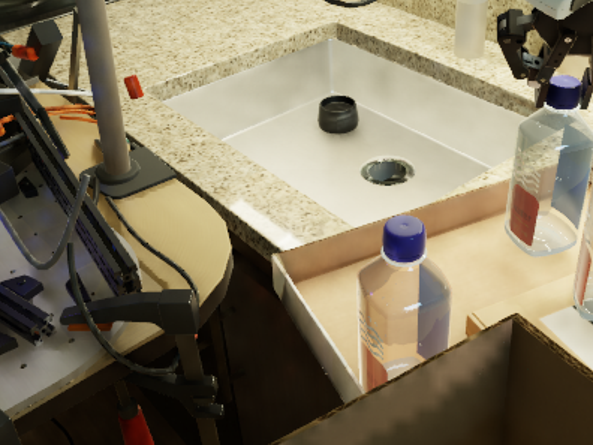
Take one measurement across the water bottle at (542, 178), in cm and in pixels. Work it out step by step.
Real size ≈ 7.3 cm
Opposite edges: (510, 174), (588, 185)
Size in pixels = √((588 − 510)² + (185 − 174)²) = 79 px
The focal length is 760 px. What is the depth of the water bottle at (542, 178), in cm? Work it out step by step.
Depth = focal length × real size ÷ size in pixels = 760 × 7.3 ÷ 79 = 70.2 cm
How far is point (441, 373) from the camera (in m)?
0.34
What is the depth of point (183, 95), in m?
1.21
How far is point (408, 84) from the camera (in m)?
1.26
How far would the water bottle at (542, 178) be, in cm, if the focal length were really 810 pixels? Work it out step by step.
Depth = focal length × real size ÷ size in pixels = 810 × 7.3 ÷ 79 = 74.8 cm
